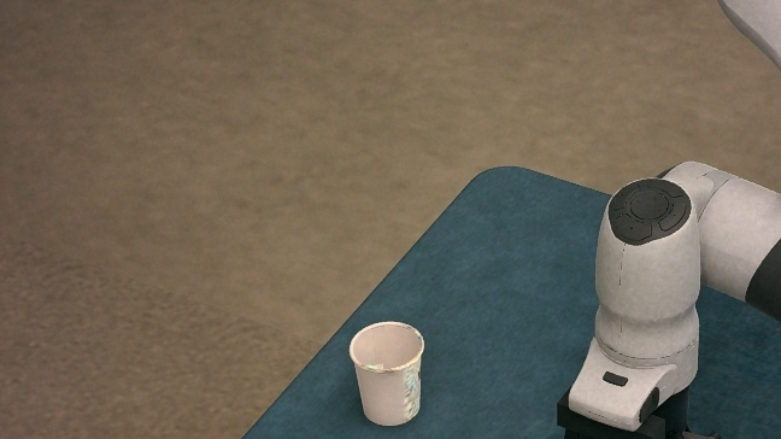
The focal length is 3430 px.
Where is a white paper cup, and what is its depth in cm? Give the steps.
Location: (399, 384)
Opposite edges: (386, 322), (386, 425)
Size in the image = 425 − 322 = 103 px
Physical size ≈ 9.7 cm
Distance = focal length × physical size / size in the image = 3430 × 9.7 / 103 = 323.0 cm
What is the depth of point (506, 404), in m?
3.25
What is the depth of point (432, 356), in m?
3.31
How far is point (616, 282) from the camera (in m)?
2.83
